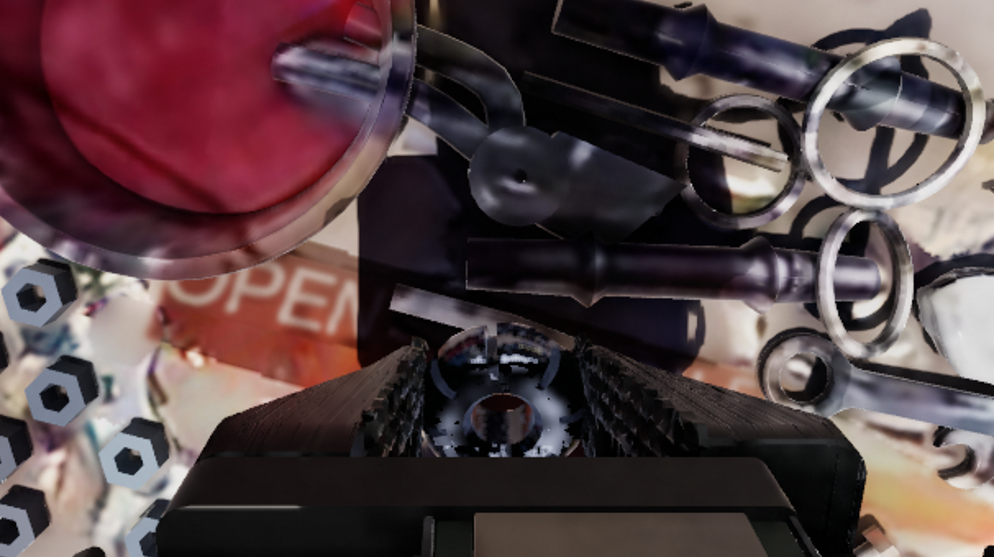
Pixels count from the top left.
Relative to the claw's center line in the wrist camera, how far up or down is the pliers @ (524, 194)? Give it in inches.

1.3 inches up

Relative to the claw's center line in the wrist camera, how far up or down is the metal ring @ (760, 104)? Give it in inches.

2.2 inches up

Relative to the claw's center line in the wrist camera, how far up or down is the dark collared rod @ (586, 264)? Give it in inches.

0.6 inches up

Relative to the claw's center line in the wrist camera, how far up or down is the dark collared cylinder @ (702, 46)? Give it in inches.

2.9 inches up

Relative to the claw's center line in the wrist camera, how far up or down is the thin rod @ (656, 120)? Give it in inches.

2.1 inches up

